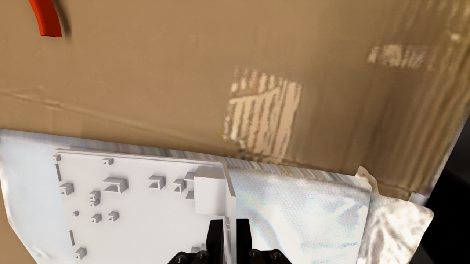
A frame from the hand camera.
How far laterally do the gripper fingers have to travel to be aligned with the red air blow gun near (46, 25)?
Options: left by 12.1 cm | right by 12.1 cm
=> left by 12.1 cm
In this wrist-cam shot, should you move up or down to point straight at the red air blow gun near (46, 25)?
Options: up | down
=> up
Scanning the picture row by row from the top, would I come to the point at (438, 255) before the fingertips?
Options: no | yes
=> no
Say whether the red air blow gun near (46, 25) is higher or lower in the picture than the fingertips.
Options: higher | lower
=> higher
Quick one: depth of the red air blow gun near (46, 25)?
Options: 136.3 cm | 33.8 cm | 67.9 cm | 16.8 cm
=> 16.8 cm
